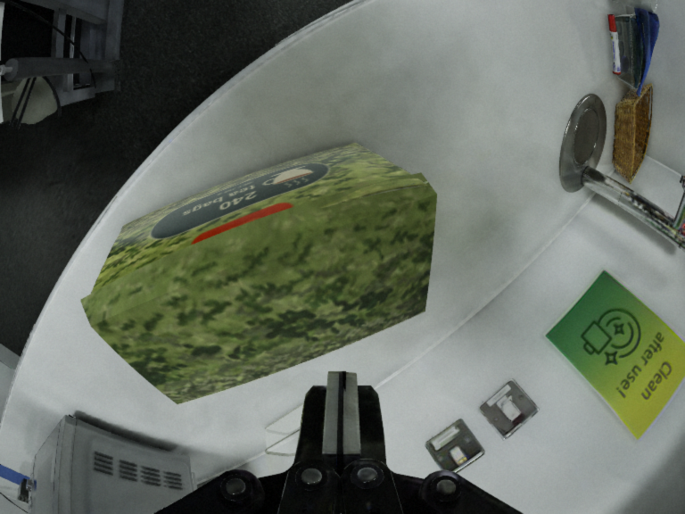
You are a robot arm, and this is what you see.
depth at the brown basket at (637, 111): 0.44 m.
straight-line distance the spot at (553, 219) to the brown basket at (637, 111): 0.45 m.
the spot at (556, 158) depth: 0.43 m.
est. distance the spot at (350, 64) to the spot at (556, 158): 0.42 m.
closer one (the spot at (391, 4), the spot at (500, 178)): The spot at (391, 4).
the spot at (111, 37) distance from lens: 0.57 m.
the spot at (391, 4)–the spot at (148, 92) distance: 1.00 m.
